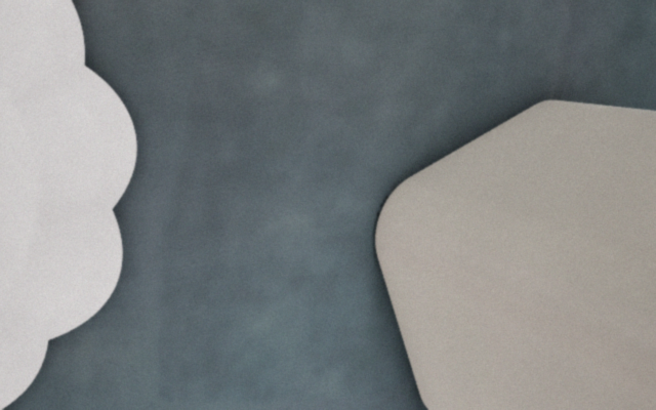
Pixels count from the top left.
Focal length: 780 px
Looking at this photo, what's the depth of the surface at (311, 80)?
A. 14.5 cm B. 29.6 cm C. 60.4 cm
B.

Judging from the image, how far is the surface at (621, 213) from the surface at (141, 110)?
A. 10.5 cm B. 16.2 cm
B.

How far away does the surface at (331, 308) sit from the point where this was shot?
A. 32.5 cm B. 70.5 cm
A.

